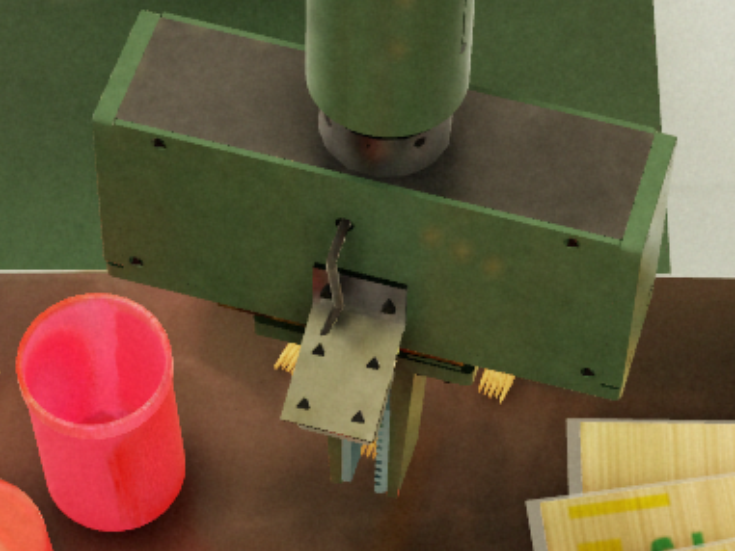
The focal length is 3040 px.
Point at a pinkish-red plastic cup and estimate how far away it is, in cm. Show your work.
Pixel: (112, 367)
Opposite edges: (35, 429), (173, 394)
Size in pixels = sqrt((173 - 35)^2 + (429 - 394)^2) = 142 px
Real size ≈ 4.4 cm
Depth = focal length * real size / size in pixels = 3040 * 4.4 / 142 = 94.2 cm
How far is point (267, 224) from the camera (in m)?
0.842
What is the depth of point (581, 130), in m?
0.831
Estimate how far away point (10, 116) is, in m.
1.670
